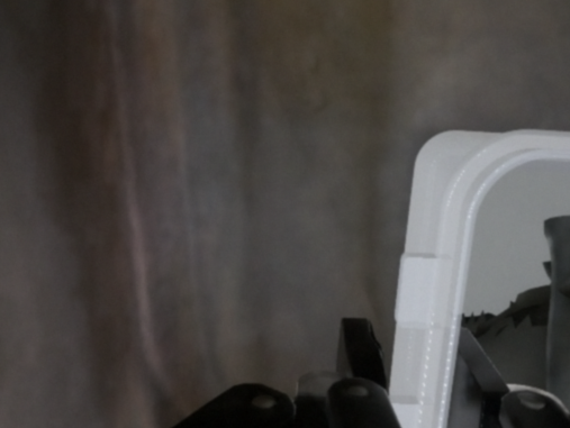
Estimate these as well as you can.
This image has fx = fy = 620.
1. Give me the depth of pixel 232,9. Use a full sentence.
Relative to the camera, pixel 232,9 sits at a depth of 19.9 cm.
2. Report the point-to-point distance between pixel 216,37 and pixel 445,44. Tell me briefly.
The distance from pixel 216,37 to pixel 445,44 is 7.8 cm.
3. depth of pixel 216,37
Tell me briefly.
Looking through the camera, pixel 216,37 is about 20.0 cm away.
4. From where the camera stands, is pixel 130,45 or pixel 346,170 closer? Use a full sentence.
Pixel 130,45 and pixel 346,170 differ in depth, and the closer of them is pixel 130,45.
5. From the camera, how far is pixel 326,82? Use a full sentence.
Seen from the camera, pixel 326,82 lies at a depth of 20.9 cm.
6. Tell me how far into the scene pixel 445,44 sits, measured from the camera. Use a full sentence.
As far as I can tell, pixel 445,44 is 21.0 cm from the camera.
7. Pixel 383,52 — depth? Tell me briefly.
Pixel 383,52 sits 20.9 cm from the camera.
